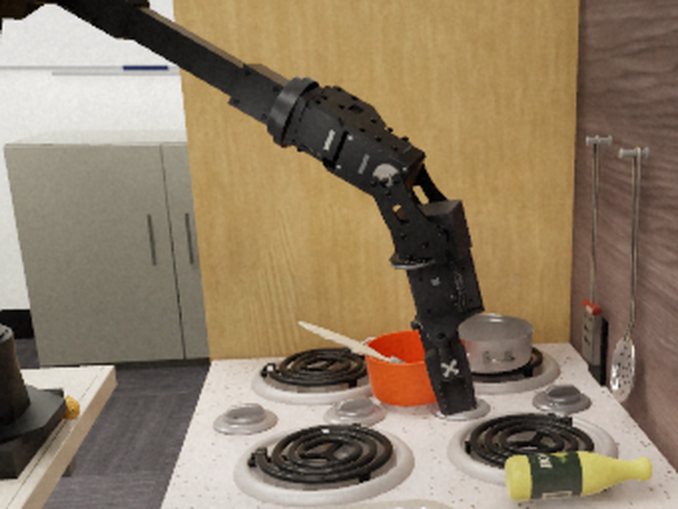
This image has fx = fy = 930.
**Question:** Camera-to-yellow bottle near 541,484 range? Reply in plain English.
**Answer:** The camera is 62.7cm from the yellow bottle near 541,484.

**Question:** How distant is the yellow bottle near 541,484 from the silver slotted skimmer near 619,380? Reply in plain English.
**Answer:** Somewhere around 19.8cm.

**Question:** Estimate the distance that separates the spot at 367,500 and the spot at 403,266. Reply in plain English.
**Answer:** I get 17.5cm.

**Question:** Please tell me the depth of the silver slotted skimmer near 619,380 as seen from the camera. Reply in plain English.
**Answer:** The silver slotted skimmer near 619,380 sits about 78.7cm away.

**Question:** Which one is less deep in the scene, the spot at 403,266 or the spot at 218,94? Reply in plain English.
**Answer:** The spot at 403,266 is in front.

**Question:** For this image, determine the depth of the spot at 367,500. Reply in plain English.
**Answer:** I'd say 66.7cm.

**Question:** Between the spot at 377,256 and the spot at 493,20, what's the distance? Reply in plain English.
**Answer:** 26.2cm or so.

